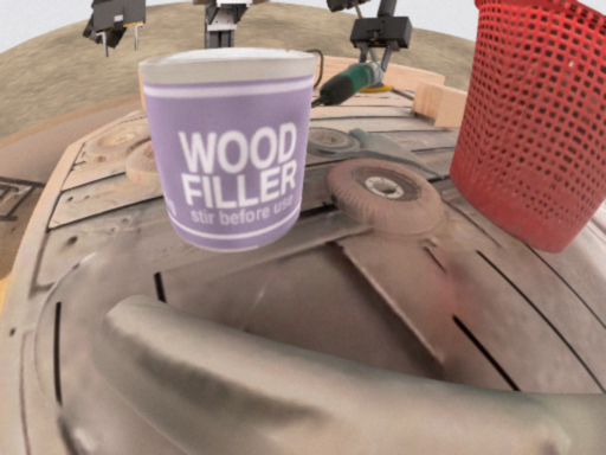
Please tell me the depth of the thick wooden beam at pixel (444, 110) as seen from the camera. Tell me briefly. Answer: Around 462 mm.
Tell me how far into the scene the grey-green sandpaper scrap at pixel (375, 140) sits, measured from the camera. Answer in a sentence. Answer: The grey-green sandpaper scrap at pixel (375, 140) sits about 331 mm away.
What distance is the point at (212, 14) from the camera at? Answer in a sentence. Answer: It's roughly 823 mm from the lens.
Work out how far the purple wood filler tub at pixel (201, 109) is from the camera's viewpoint. Answer in a sentence. Answer: That's 111 mm.
camera to the brown flap disc at pixel (414, 217) distance pls
Tell me briefly. Answer: 206 mm, roughly.
